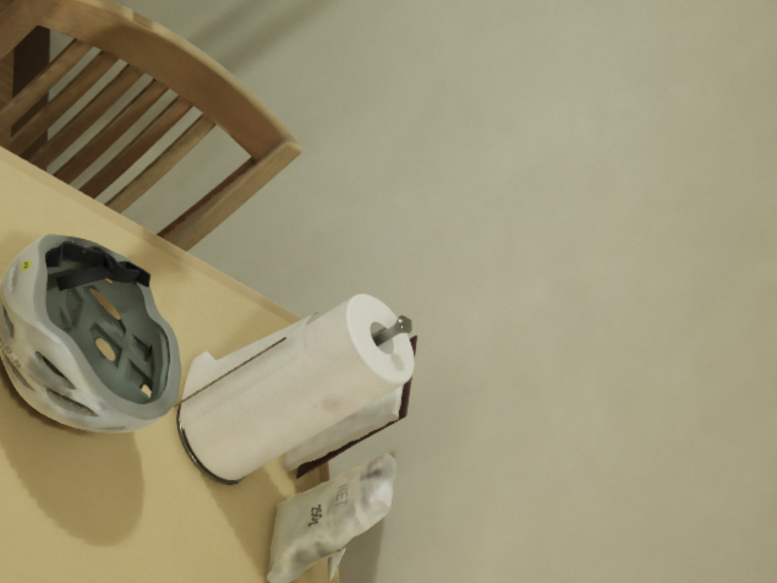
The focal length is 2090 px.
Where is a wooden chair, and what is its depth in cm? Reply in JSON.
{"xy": [240, 110], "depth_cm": 286.3}
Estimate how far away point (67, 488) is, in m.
2.364
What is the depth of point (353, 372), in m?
2.435
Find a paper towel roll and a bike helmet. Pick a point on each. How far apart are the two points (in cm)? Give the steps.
Paper towel roll: at (228, 429), depth ≈ 252.6 cm
Bike helmet: at (61, 370), depth ≈ 227.4 cm
Difference across the image ≈ 18.1 cm
Depth difference = 252.6 − 227.4 = 25.2 cm
Distance = √(difference across the image² + depth difference²) = √(18.1² + 25.2²) = 31.0 cm
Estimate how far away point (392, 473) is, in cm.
253.8
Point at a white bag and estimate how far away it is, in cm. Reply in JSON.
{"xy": [368, 492], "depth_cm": 250.9}
